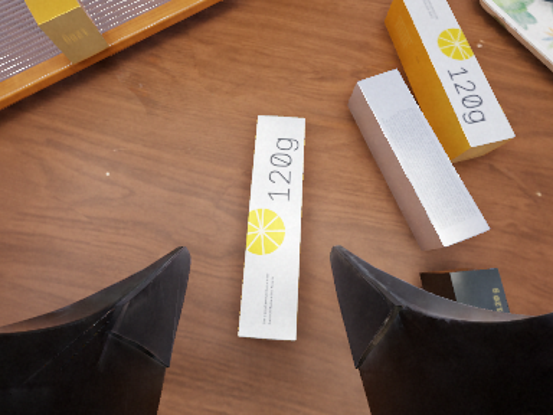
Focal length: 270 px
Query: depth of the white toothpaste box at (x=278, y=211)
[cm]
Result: 22.6
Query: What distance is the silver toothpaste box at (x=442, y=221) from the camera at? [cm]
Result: 22.8
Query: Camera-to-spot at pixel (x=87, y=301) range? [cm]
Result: 8.0
